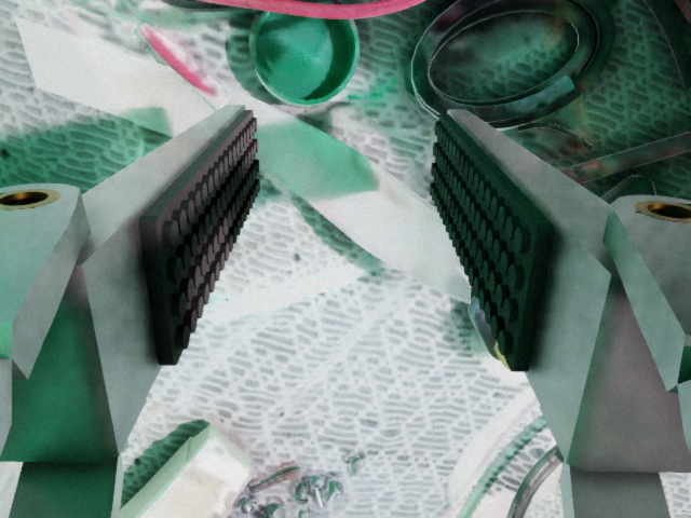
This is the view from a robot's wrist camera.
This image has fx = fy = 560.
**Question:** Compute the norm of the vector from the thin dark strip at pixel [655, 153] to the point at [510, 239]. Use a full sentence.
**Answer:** The actual distance between the thin dark strip at pixel [655, 153] and the point at [510, 239] is close to 134 mm.

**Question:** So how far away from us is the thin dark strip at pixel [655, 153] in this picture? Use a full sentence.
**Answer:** The estimated depth of the thin dark strip at pixel [655, 153] from the camera is 175 mm.

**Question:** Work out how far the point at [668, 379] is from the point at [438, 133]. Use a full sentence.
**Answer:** A straight line from the point at [668, 379] to the point at [438, 133] would be 96 mm long.

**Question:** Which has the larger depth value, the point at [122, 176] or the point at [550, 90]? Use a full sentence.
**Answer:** Comparing the point at [550, 90] and the point at [122, 176], the more distant object is the point at [550, 90].

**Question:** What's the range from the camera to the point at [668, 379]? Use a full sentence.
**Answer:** The camera depth at the point at [668, 379] is 33 mm.

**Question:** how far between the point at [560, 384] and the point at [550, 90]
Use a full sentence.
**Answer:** Going straight from the point at [560, 384] to the point at [550, 90] covers 125 mm.

